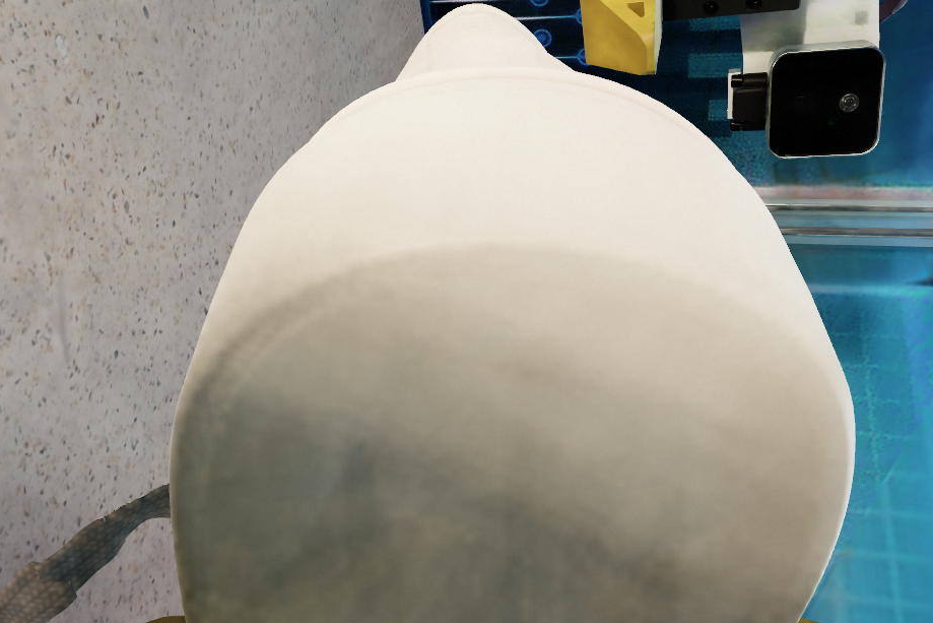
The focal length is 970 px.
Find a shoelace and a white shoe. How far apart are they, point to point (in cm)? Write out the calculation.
Shoelace: at (96, 540), depth ≈ 20.3 cm
White shoe: at (459, 483), depth ≈ 10.5 cm
Gap in the image plane ≈ 7.4 cm
Depth gap = 20.3 - 10.5 = 9.8 cm
Total distance = √(gap in the image plane² + depth gap²) = √(7.4² + 9.8²) = 12.3 cm
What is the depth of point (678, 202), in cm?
9.3
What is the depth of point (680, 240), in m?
0.088
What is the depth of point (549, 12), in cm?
83.6
